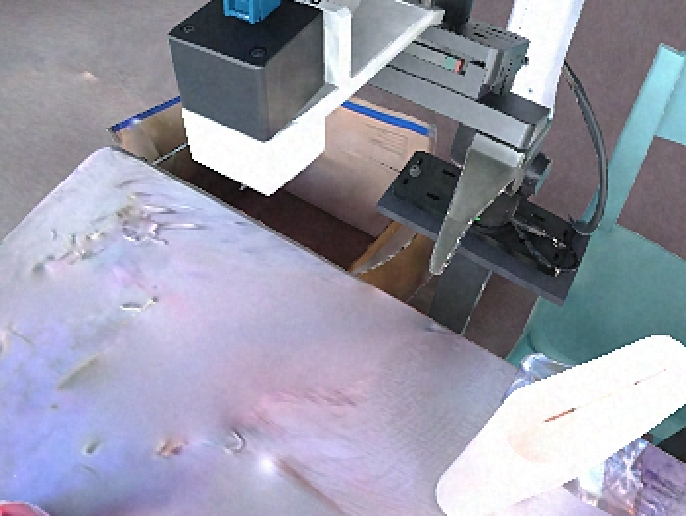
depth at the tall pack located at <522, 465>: 0.324 meters.
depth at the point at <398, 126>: 0.938 meters.
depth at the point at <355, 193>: 1.100 meters.
